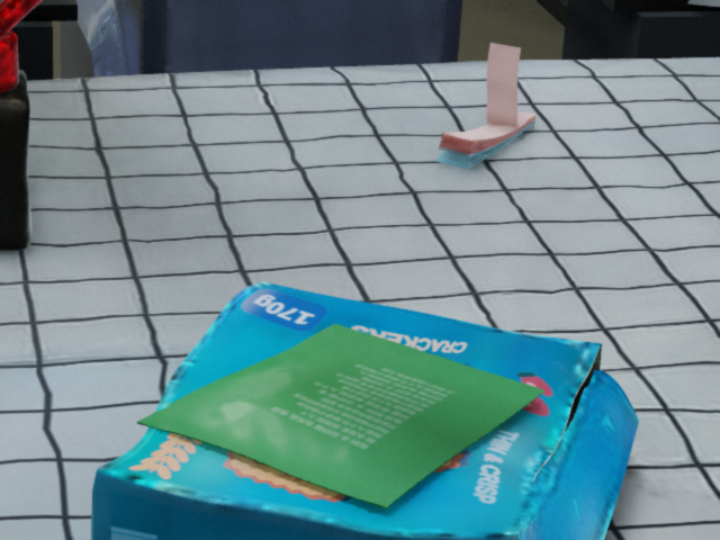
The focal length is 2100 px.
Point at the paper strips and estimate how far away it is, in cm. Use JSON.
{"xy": [483, 141], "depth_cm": 104.7}
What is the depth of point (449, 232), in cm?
97.0
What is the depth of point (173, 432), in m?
0.684
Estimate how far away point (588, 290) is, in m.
0.919
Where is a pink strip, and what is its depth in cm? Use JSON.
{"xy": [497, 70], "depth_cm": 107.5}
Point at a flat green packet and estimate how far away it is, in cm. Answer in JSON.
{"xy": [330, 428], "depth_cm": 68.4}
